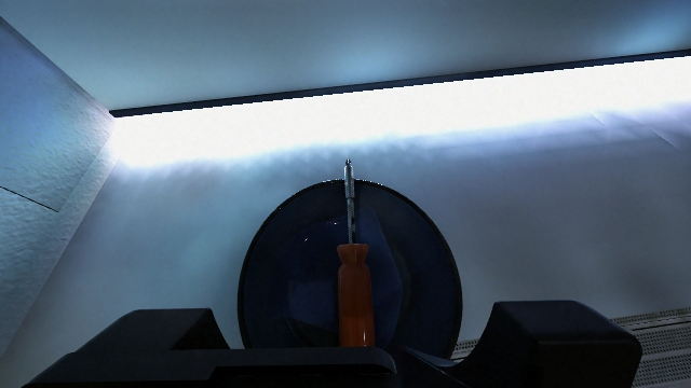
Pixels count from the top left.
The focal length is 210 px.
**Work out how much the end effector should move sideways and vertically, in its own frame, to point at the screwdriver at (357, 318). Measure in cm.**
right: 0.5 and down: 1.1

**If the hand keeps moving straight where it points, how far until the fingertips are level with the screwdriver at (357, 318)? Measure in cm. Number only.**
3.9

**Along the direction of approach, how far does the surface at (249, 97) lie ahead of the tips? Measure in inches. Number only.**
10.1

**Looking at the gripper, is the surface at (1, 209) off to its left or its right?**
left

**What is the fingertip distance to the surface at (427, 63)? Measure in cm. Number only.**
38.7

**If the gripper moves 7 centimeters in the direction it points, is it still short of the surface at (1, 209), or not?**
yes

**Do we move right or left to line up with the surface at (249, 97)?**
left

